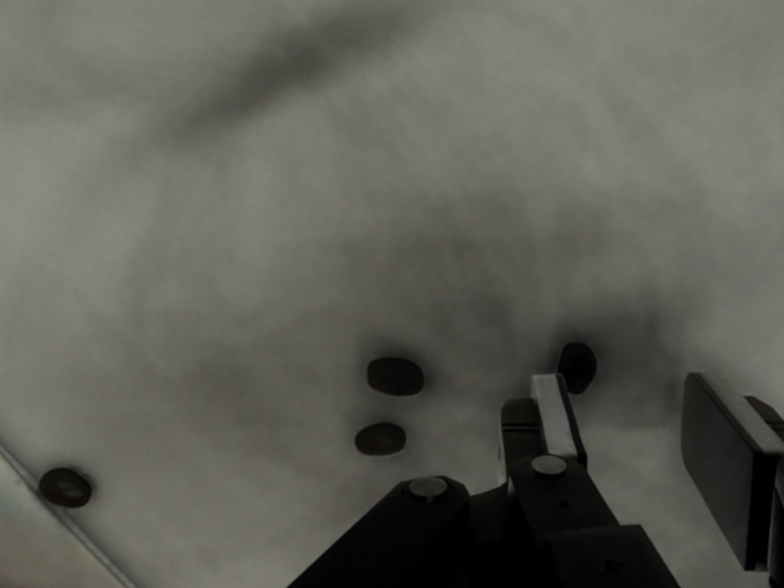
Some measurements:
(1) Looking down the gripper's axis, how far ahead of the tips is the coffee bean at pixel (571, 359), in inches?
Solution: 0.3 inches
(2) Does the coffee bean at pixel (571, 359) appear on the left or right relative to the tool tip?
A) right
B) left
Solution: B) left
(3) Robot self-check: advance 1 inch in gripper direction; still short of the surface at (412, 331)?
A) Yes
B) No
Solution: B) No
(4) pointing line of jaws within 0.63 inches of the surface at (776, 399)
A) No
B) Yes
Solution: A) No
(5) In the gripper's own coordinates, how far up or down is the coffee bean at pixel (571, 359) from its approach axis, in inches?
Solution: 0.4 inches up
